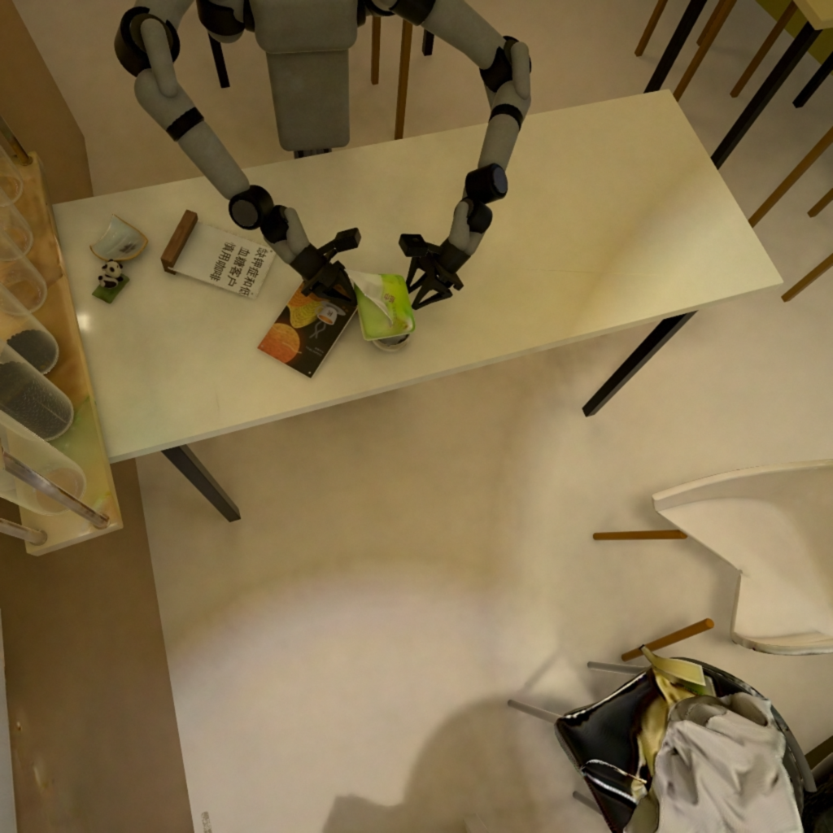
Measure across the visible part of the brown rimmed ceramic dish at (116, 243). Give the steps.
Physical span: about 7.9 cm
Endpoints: (104, 234), (135, 256)
Apparent span = sqrt((135 - 104)^2 + (256 - 234)^2) = 38 px
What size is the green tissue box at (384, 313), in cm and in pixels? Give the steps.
Physical span: about 12.2 cm
Endpoints: (374, 274), (390, 337)
Apparent span = sqrt((390 - 374)^2 + (337 - 274)^2) = 65 px
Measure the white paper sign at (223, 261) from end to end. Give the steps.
Physical span: about 19.8 cm
Endpoints: (170, 237), (263, 279)
Apparent span = sqrt((263 - 170)^2 + (279 - 237)^2) = 102 px
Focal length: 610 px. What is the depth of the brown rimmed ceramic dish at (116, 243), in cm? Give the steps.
Distance = focal length * physical span / apparent span = 610 * 7.9 / 38 = 126.8 cm
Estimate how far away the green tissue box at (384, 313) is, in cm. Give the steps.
Distance = focal length * physical span / apparent span = 610 * 12.2 / 65 = 114.5 cm
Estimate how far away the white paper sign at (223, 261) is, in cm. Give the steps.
Distance = focal length * physical span / apparent span = 610 * 19.8 / 102 = 118.4 cm
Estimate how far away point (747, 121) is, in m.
2.166
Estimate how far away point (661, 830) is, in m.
1.232
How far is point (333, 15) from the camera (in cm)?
115.0
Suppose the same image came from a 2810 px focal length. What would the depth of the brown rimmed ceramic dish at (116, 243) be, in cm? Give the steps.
Distance = focal length * physical span / apparent span = 2810 * 7.9 / 38 = 584.2 cm
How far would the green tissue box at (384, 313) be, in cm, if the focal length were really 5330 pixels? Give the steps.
Distance = focal length * physical span / apparent span = 5330 * 12.2 / 65 = 1000.4 cm
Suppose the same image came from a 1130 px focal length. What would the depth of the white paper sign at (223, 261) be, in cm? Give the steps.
Distance = focal length * physical span / apparent span = 1130 * 19.8 / 102 = 219.4 cm
